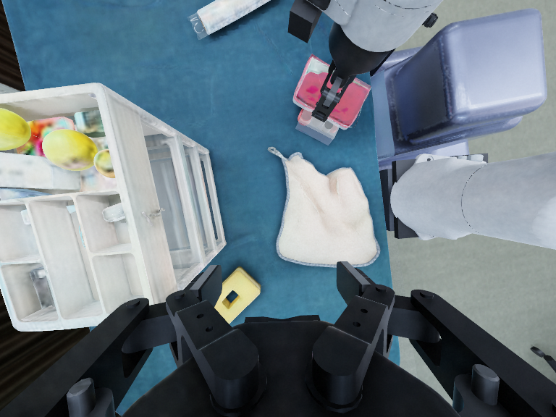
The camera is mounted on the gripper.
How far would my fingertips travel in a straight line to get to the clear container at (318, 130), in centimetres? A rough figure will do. 32 centimetres
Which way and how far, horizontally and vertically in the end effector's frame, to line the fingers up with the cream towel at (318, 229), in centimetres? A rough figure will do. right 9 centimetres, down 2 centimetres
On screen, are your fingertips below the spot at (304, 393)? no
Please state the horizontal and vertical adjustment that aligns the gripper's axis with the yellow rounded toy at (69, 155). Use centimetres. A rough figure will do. left 18 centimetres, up 9 centimetres
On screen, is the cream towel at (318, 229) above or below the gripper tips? above
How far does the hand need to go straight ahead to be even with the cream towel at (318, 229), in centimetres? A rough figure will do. 25 centimetres
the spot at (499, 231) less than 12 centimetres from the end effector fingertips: no
